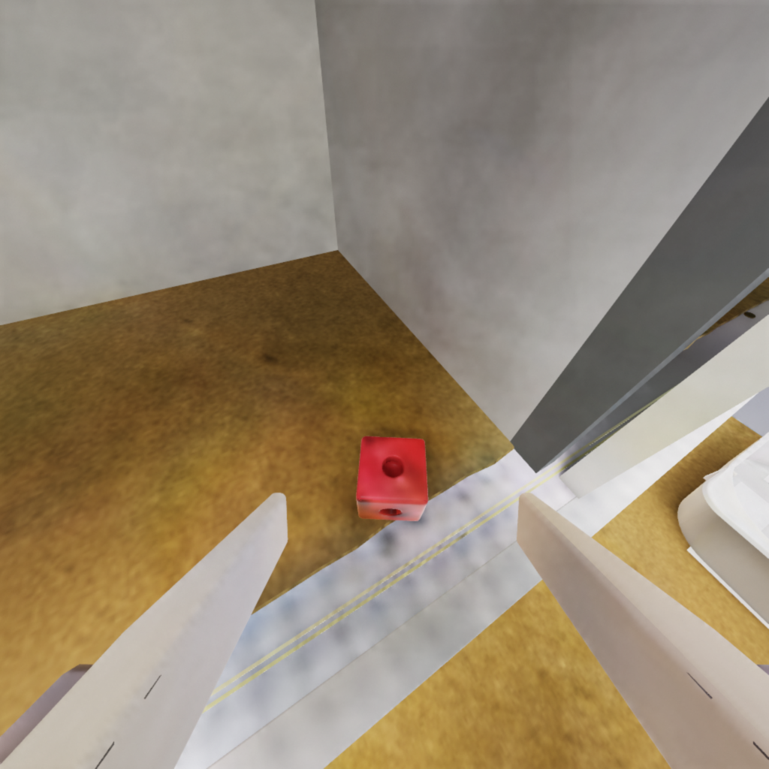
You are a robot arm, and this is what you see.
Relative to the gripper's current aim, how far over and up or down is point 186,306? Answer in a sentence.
To face point 186,306 head-on, the hand should translate 19.3 cm to the left and 9.8 cm up.
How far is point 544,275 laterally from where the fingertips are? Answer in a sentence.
To be in line with point 544,275, the fingertips should slide 6.7 cm to the right.
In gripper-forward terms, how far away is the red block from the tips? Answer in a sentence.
Along the gripper's pointing direction, the red block lies ahead of the fingertips by 4.0 cm.
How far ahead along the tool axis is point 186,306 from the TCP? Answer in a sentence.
The remaining forward travel before the fingers are even with point 186,306 is 18.9 cm.
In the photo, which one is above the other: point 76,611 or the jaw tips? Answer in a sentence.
In the photo, the jaw tips are above point 76,611.
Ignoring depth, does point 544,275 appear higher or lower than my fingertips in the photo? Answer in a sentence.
Point 544,275 is higher in the photo.
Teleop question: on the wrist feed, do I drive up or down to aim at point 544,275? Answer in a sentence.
Per the wrist feed, pointing the jaws at point 544,275 needs a move up.
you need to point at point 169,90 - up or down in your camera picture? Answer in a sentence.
For pointing at point 169,90, the required shift in the wrist image is up.
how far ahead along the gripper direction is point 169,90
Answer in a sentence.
In the gripper's forward direction, the gap from the tips to point 169,90 measures 13.6 cm.
